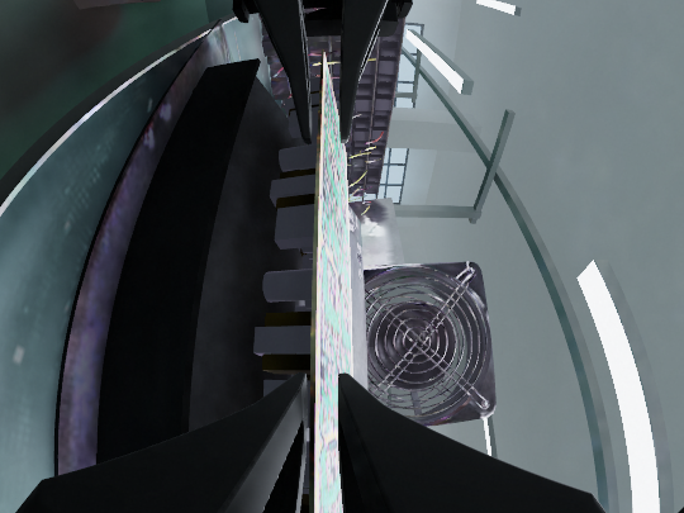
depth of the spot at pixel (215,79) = 16.3 cm
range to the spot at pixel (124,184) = 10.8 cm
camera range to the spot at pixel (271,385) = 9.7 cm
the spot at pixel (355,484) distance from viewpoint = 5.9 cm
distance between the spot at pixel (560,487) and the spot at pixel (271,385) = 9.3 cm
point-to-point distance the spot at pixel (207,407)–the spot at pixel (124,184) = 9.9 cm
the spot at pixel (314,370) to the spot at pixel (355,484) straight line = 3.5 cm
